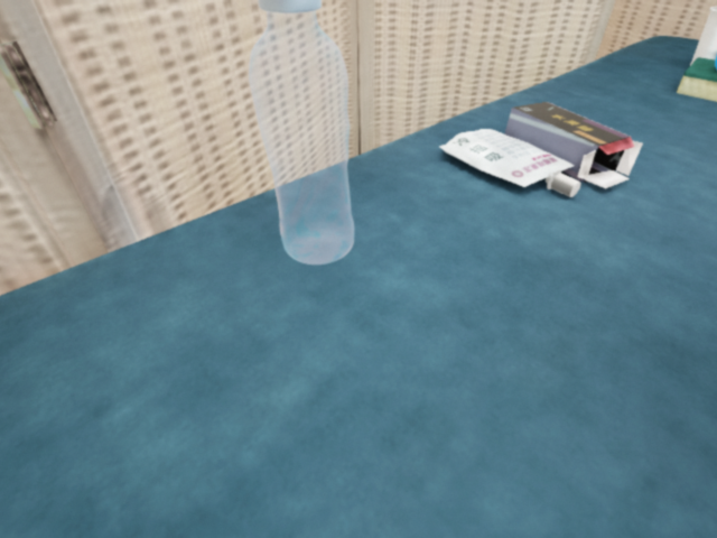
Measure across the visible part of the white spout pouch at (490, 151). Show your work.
Actual size ≈ 11.6 cm
Opposite edges: (453, 137), (555, 176)
Size in pixels = √((555 - 453)² + (176 - 137)²) = 109 px
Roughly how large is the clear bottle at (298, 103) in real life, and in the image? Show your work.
Actual size ≈ 15.1 cm
Opposite edges: (295, 13), (306, 263)
Size in pixels = √((306 - 295)² + (263 - 13)²) = 250 px
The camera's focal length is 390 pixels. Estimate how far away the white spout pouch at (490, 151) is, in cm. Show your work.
Depth = focal length × actual size / size in pixels = 390 × 11.6 / 109 = 41.5 cm
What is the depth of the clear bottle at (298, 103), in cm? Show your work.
Depth = focal length × actual size / size in pixels = 390 × 15.1 / 250 = 23.6 cm
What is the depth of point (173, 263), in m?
0.296
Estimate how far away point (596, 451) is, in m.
0.197
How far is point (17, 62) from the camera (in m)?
0.228
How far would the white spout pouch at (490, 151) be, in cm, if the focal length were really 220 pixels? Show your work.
Depth = focal length × actual size / size in pixels = 220 × 11.6 / 109 = 23.4 cm
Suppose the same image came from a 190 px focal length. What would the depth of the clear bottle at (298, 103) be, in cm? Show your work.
Depth = focal length × actual size / size in pixels = 190 × 15.1 / 250 = 11.5 cm
